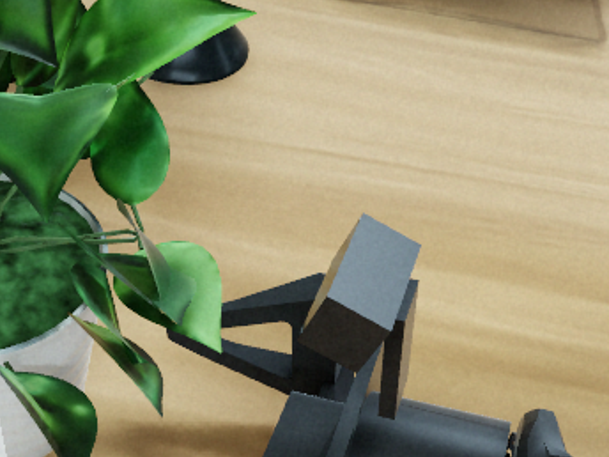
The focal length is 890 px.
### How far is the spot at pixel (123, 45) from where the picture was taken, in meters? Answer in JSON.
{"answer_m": 0.276}

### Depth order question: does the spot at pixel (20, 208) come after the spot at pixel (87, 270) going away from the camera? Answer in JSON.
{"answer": true}

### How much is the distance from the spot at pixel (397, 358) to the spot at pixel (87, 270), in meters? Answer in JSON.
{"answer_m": 0.111}

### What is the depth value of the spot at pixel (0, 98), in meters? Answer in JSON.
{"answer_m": 0.250}

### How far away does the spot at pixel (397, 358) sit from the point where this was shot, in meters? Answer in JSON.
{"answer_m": 0.285}

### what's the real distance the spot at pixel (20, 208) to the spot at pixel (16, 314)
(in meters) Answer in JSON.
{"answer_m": 0.061}

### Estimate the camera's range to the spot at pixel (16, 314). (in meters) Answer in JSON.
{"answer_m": 0.323}

